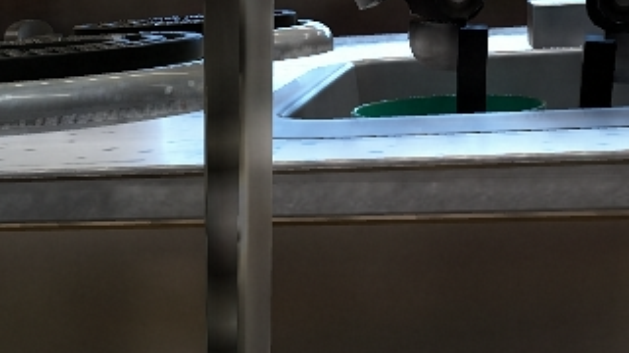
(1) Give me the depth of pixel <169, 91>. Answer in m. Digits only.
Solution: 0.266
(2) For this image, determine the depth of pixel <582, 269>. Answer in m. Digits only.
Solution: 0.182
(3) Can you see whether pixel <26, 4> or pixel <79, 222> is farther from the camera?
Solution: pixel <26, 4>
